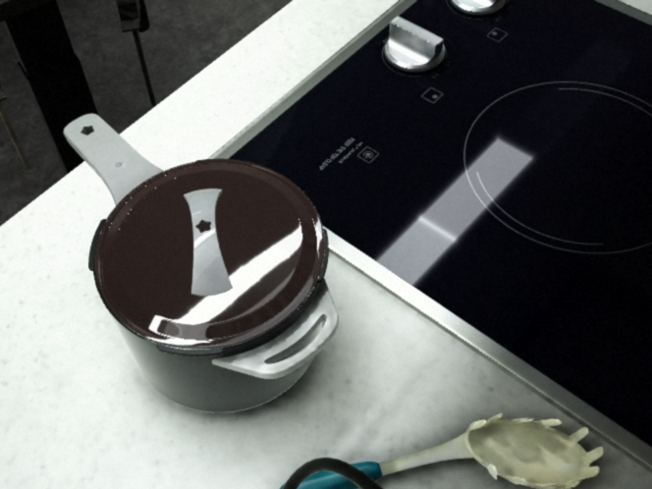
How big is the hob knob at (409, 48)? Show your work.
True span ~ 4.0 cm
Opposite edges: (388, 37), (439, 63)
Apparent span = sqrt((439 - 388)**2 + (63 - 37)**2) = 57 px
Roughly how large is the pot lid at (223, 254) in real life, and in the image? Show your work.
True span ~ 11.2 cm
Opposite edges: (95, 254), (325, 254)
Apparent span = 325 - 95 = 230 px
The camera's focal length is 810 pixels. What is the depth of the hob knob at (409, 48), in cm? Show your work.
Distance from the camera = focal length * true span / apparent span = 810 * 4.0 / 57 = 56.8 cm
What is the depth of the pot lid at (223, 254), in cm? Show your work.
Distance from the camera = focal length * true span / apparent span = 810 * 11.2 / 230 = 39.4 cm
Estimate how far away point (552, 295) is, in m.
0.458
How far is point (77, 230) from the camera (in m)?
0.513
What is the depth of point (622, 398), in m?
0.421
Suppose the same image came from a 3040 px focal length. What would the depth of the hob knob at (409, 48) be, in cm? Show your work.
Distance from the camera = focal length * true span / apparent span = 3040 * 4.0 / 57 = 213.3 cm
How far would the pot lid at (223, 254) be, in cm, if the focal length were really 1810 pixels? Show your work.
Distance from the camera = focal length * true span / apparent span = 1810 * 11.2 / 230 = 88.1 cm
